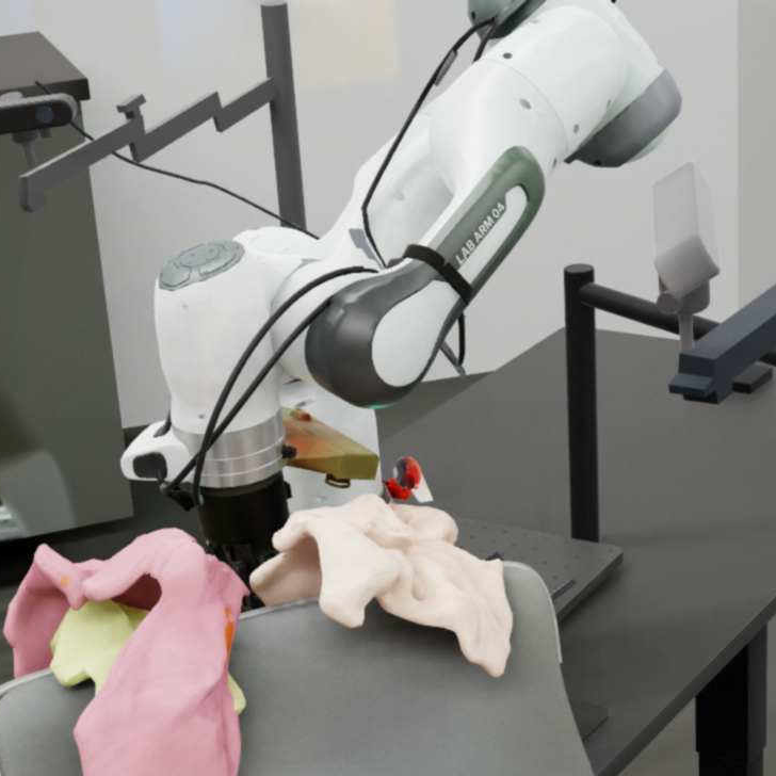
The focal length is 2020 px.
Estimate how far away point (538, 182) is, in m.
1.61
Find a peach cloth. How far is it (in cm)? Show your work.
Location: (392, 553)
Endpoints: (273, 533), (509, 606)
Apparent size = sqrt((509 - 273)^2 + (606 - 533)^2) = 247 px
Physical size: about 18.4 cm
Depth = focal length * physical size / apparent size = 2020 * 18.4 / 247 = 150.5 cm
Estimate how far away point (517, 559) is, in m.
2.15
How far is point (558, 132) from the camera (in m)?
1.66
